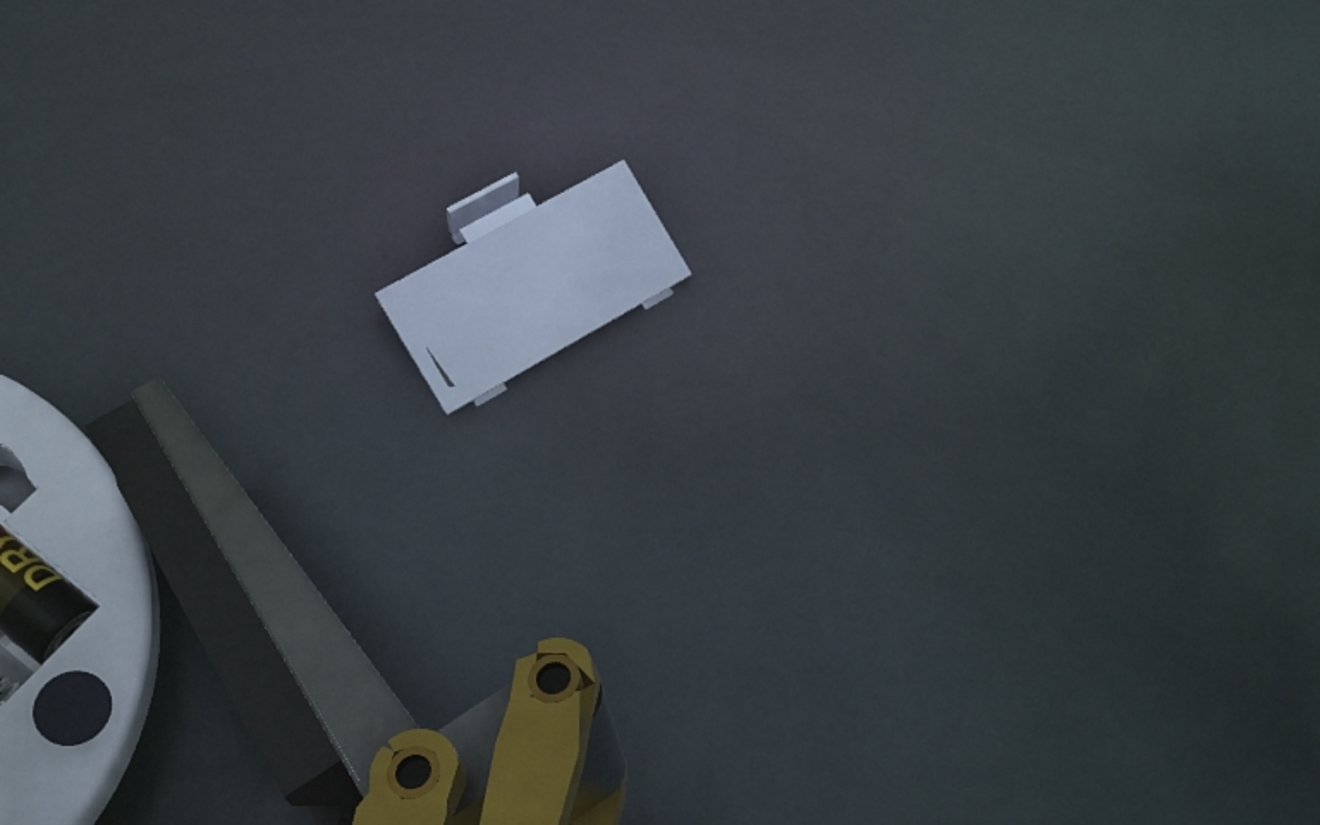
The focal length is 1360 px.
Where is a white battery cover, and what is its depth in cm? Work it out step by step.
Pixel: (533, 296)
Edges: (402, 341), (647, 200)
Apparent size = sqrt((647 - 402)^2 + (341 - 200)^2) = 283 px
Actual size ≈ 4.9 cm
Distance from the camera = focal length * actual size / apparent size = 1360 * 4.9 / 283 = 23.5 cm
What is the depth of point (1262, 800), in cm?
21.6
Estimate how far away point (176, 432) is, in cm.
18.8
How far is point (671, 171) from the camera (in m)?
0.247
